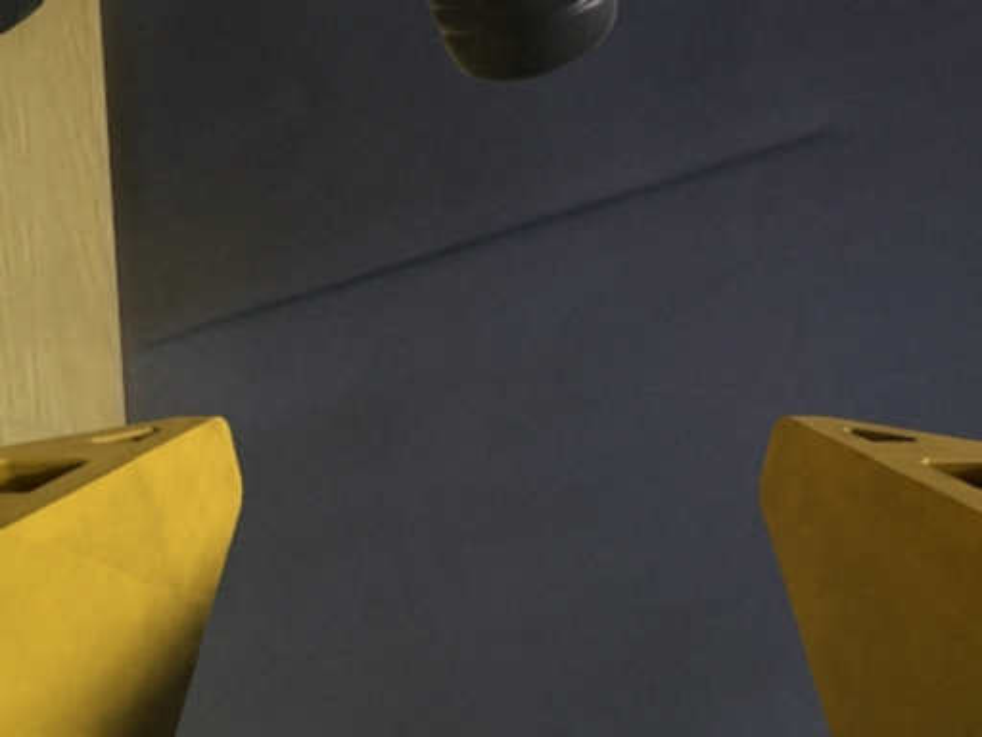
(1) pointing at pixel (442,22): required horizontal and vertical move
Answer in a sentence.
Solution: Getting the TCP in line with pixel (442,22) takes 9mm to the left and 49mm up.
(2) Sideways distance, fingertips to pixel (50,93)? Answer in a sentence.
Solution: The lateral offset of pixel (50,93) from the gripper fingertips is 235mm to the left.
(3) need to line the fingers up with pixel (79,156), which way, left or right? Answer in a sentence.
Solution: Relative to the end effector, pixel (79,156) falls on the left.
